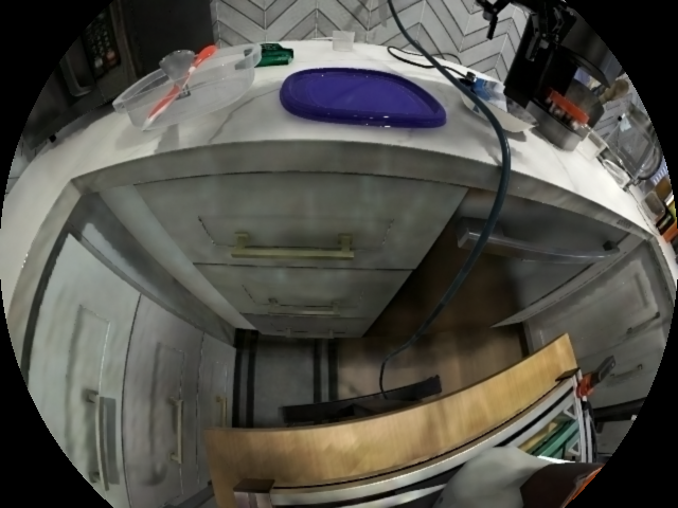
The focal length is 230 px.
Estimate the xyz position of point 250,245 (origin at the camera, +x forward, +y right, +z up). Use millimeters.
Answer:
(309, -123, 12)

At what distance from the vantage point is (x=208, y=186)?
0.689ft

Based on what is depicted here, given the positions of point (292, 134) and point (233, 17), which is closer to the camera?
point (292, 134)

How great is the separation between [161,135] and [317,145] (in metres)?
0.16

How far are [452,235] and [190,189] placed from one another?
326 mm

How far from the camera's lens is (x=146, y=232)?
296mm

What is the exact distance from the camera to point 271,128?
0.526ft

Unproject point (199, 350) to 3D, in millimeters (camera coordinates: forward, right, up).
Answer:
(507, -368, -256)

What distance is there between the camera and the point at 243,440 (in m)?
0.19

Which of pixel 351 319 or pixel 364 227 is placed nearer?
pixel 364 227

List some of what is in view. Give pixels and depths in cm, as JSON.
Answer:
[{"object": "drawer", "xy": [148, 378], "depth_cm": 28.9}, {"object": "purple lunch box lid", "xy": [385, 89], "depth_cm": 22.6}]

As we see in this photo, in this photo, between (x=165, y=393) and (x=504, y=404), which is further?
(x=165, y=393)

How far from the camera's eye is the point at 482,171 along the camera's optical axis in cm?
17.2

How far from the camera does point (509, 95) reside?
0.28 m

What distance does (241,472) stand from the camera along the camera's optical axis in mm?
166

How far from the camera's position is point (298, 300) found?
0.49m

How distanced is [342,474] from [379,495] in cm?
5.0

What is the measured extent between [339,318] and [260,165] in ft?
1.65
